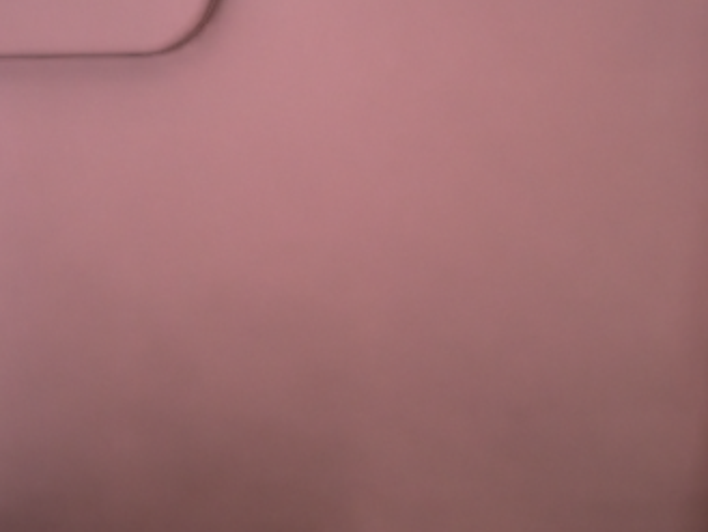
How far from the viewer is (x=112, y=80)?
0.083 m

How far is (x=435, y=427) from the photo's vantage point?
8.8 centimetres

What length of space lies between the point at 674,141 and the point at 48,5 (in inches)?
1.95

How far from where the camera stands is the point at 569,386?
0.087 meters

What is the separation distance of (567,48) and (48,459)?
5.4 cm

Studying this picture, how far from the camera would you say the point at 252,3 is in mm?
82

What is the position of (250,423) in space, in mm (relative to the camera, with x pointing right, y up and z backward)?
(-9, -13, -88)

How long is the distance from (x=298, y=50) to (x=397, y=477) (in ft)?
0.118

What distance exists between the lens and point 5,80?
0.083 meters

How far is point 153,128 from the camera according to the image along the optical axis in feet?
0.274

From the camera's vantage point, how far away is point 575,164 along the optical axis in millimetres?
84

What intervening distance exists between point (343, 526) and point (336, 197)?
1.12 inches

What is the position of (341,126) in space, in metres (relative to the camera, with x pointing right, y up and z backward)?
(-0.001, 0.011, -0.084)

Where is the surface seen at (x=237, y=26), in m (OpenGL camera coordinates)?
(-0.009, 0.018, -0.082)

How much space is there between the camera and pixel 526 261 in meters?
0.086

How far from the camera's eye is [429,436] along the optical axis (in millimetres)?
88
